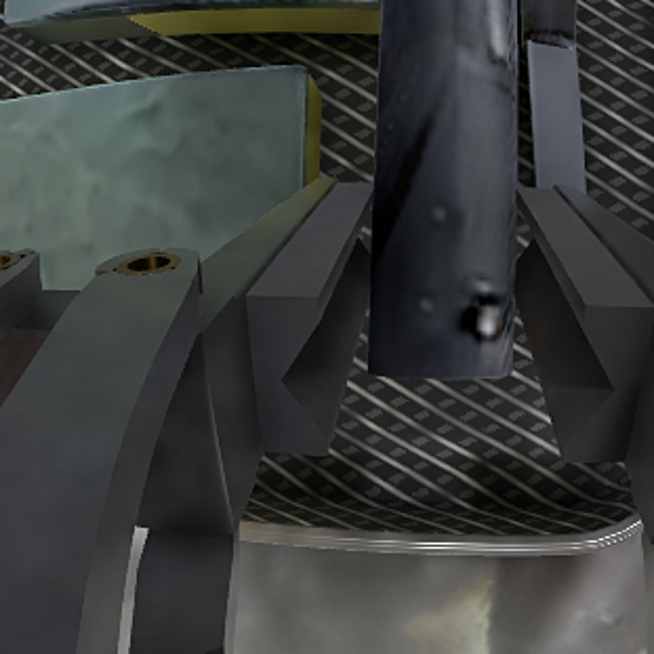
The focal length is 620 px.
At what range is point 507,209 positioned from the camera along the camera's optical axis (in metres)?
0.108

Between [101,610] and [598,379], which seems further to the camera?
[598,379]

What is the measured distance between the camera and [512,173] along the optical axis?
0.357 ft

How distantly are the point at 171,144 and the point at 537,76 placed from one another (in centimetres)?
9.3

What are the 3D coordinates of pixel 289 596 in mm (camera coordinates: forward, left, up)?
(174, 13, -80)

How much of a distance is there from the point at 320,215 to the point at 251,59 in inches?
3.71

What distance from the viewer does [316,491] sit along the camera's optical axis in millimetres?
166

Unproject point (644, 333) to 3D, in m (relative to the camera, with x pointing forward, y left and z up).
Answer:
(0.057, -0.032, -0.001)

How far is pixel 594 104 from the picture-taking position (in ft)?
0.483

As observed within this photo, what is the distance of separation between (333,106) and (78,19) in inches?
3.13

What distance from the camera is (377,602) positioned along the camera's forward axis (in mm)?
169

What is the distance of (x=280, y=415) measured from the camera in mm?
68

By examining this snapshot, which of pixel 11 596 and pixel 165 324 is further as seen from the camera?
pixel 165 324

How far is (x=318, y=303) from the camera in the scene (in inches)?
2.42

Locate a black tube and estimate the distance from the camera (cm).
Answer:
[436,66], 10.4 cm

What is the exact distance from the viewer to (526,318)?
0.313 feet

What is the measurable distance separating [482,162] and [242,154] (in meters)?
0.063
